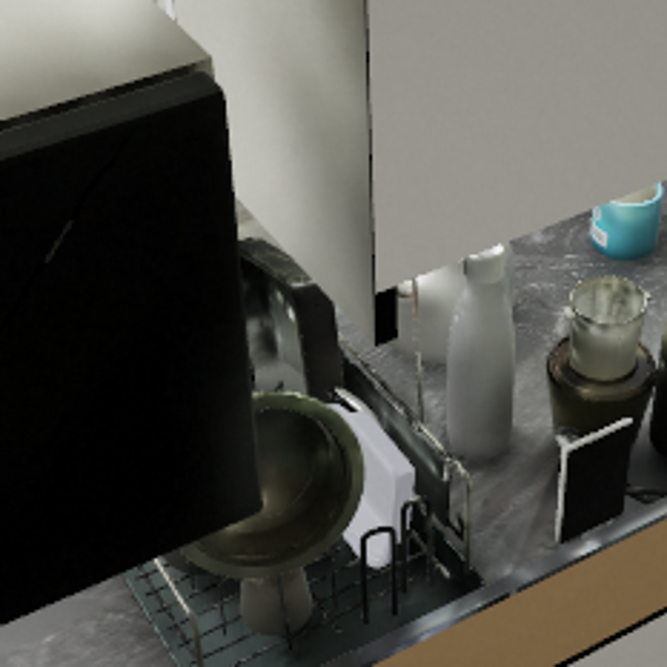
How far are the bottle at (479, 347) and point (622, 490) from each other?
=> 0.24 m
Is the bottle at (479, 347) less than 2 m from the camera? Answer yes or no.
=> yes
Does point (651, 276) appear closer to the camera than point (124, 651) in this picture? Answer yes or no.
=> no
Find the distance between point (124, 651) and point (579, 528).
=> 0.45 m
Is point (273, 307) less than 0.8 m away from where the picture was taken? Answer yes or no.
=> no
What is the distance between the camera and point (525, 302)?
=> 1.78 m
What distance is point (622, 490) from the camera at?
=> 1.31 m
